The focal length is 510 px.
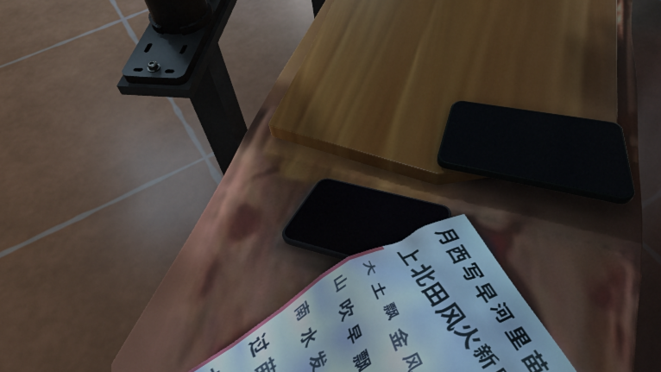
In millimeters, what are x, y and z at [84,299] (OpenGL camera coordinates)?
(-452, -208, -960)

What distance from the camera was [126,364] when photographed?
397 mm

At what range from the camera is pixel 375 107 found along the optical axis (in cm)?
51.1

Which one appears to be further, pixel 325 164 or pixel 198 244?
pixel 325 164

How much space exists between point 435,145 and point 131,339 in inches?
12.07

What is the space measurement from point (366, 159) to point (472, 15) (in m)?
0.233

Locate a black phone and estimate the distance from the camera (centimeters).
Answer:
(582, 154), 43.8 centimeters

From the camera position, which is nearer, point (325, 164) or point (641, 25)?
point (325, 164)

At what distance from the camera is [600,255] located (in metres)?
0.408

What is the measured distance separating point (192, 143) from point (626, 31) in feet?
2.887

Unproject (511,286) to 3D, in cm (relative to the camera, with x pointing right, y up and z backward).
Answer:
(14.2, -7.9, -39.3)

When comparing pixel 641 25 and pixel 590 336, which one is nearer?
pixel 590 336

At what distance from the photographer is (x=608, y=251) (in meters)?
0.409

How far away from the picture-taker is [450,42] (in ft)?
1.836

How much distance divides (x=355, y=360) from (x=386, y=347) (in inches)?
0.95

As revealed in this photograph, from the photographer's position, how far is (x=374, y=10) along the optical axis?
0.607 metres

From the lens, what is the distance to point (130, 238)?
1031 mm

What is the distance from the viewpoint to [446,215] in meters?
0.437
